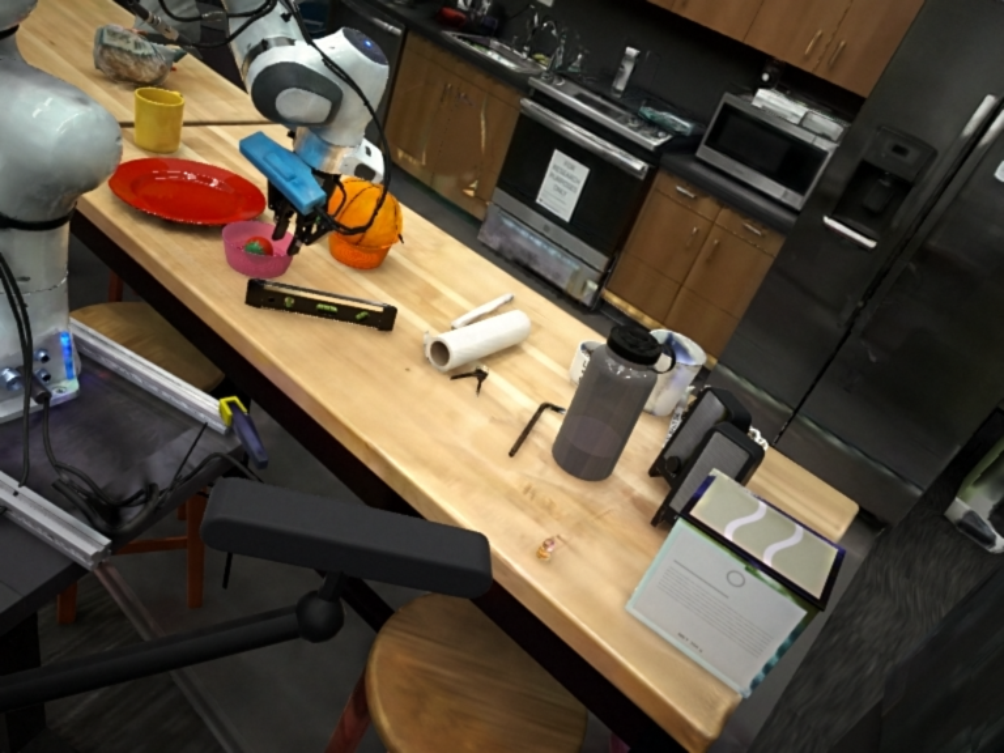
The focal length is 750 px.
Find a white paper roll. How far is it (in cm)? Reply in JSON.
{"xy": [518, 327], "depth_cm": 124.2}
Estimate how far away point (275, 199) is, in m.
1.157
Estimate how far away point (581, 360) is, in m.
1.212
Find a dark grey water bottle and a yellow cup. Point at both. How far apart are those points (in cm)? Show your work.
Dark grey water bottle: at (591, 424), depth ≈ 98.6 cm
Yellow cup: at (156, 124), depth ≈ 142.7 cm
Gap across the image ≈ 94.6 cm
Depth gap = 142.7 − 98.6 = 44.1 cm
Total distance = √(gap across the image² + depth gap²) = √(94.6² + 44.1²) = 104.4 cm
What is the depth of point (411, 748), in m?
0.985
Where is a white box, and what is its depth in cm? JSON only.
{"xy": [737, 608], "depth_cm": 77.9}
